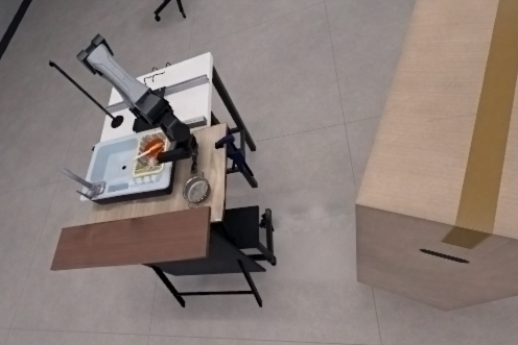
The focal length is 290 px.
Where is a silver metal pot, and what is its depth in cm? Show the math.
Pixel: (195, 193)
Endpoints: (183, 195), (208, 183)
Size in pixels = sqrt((208 - 183)^2 + (195 - 183)^2) = 28 px
True size ≈ 9.7 cm
Depth = focal length * true size / size in pixels = 290 * 9.7 / 28 = 100.5 cm
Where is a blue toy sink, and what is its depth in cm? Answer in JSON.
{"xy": [115, 166], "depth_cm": 119.3}
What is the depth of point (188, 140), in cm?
96.6
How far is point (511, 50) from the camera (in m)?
0.55
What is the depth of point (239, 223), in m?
1.33
